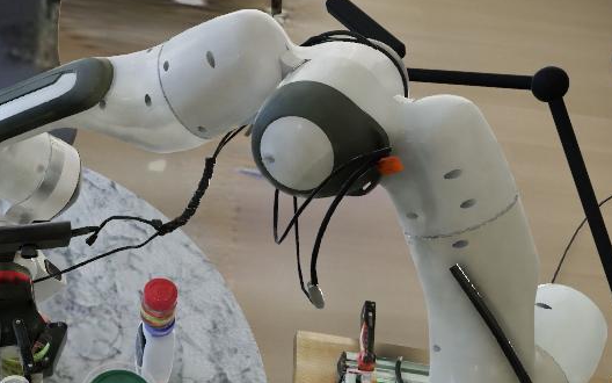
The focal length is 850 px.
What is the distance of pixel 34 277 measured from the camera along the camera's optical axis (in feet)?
3.274

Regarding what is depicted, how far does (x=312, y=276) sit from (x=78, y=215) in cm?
73.5

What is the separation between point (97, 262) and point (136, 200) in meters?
0.154

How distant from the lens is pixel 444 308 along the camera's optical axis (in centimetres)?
81.9

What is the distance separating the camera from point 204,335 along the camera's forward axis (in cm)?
126.1

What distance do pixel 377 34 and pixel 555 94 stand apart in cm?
28.5

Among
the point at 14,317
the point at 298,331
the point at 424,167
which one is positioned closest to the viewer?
the point at 424,167

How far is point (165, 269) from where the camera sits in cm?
133.3

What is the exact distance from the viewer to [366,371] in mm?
1277

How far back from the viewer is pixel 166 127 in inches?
33.31

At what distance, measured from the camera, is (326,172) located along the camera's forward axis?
0.745 meters

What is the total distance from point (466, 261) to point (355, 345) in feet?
1.944

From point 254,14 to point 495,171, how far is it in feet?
0.864

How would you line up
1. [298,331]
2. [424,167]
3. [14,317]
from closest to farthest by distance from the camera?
[424,167] < [14,317] < [298,331]

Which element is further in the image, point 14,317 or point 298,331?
point 298,331

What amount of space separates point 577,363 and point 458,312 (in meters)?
0.147

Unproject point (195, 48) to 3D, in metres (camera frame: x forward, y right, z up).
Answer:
(0.814, -0.105, 0.135)

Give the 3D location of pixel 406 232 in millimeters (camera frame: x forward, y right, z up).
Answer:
(821, 93, -39)

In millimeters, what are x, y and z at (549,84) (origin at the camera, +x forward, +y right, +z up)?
(1352, 361, 158)

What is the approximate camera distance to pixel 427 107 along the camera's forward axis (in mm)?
784

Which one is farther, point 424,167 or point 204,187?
point 204,187

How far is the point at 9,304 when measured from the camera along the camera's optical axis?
0.927m
